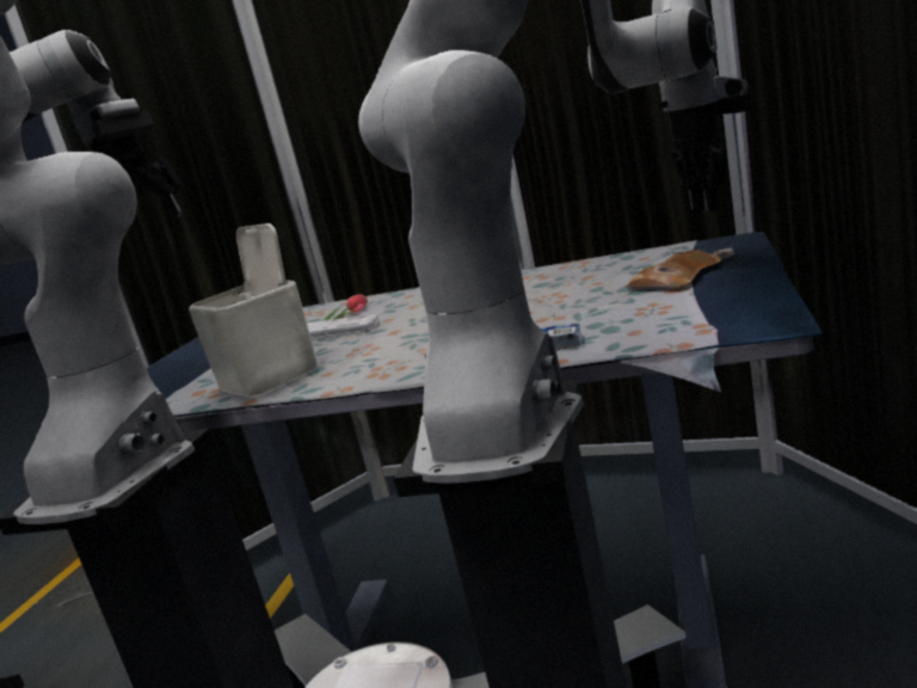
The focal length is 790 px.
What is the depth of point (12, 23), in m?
1.689
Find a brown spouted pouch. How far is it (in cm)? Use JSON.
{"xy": [672, 274], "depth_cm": 126.0}
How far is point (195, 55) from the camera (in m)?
1.947
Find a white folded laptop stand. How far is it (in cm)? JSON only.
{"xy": [364, 321], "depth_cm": 145.1}
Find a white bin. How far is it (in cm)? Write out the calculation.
Pixel: (259, 337)
Endpoints: (197, 331), (298, 293)
Apparent span = sqrt((298 - 197)**2 + (331 - 293)**2) = 108 px
Physical span ~ 17.0 cm
Depth = focal length * physical span / apparent span = 790 * 17.0 / 108 = 124.4 cm
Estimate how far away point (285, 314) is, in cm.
123.6
